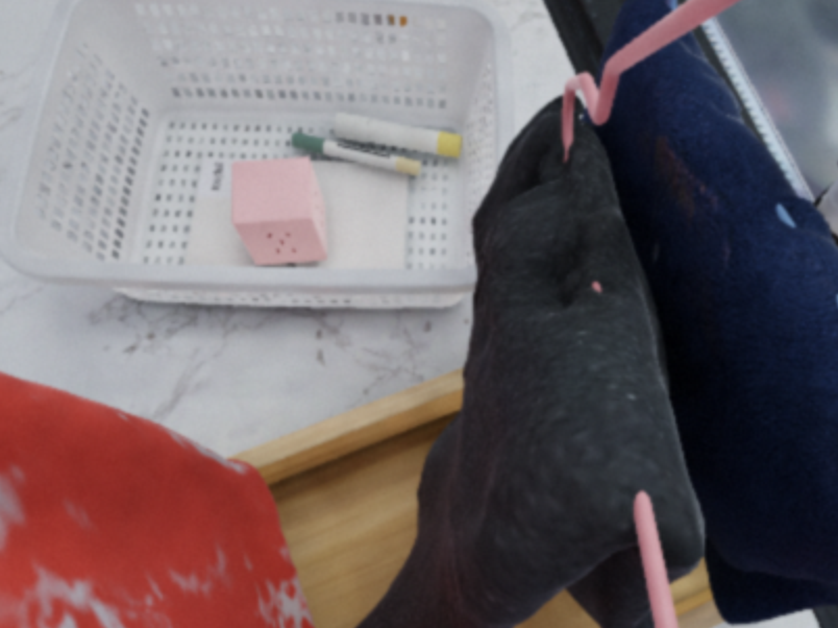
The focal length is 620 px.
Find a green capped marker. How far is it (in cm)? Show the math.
Pixel: (376, 159)
Edge pixels: (323, 146), (420, 168)
Size in the image = √((420 − 323)² + (168 − 146)²) = 99 px
Real size ≈ 9.1 cm
Distance from the camera = focal length × real size ÷ size in the image = 620 × 9.1 ÷ 99 = 57.0 cm
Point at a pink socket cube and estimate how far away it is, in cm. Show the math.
Pixel: (276, 230)
Edge pixels: (275, 158), (281, 262)
Size in the image = √((281 − 275)² + (262 − 158)²) = 104 px
Real size ≈ 8.1 cm
Distance from the camera = focal length × real size ÷ size in the image = 620 × 8.1 ÷ 104 = 48.3 cm
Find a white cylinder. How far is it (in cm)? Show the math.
Pixel: (390, 134)
Edge pixels: (367, 130), (462, 147)
Size in the image = √((462 − 367)² + (147 − 130)²) = 97 px
Real size ≈ 8.7 cm
Distance from the camera = focal length × real size ÷ size in the image = 620 × 8.7 ÷ 97 = 55.6 cm
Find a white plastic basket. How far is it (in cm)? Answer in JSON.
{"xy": [78, 19], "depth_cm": 47.6}
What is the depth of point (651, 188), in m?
0.22
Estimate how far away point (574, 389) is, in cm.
15.3
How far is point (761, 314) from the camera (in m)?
0.17
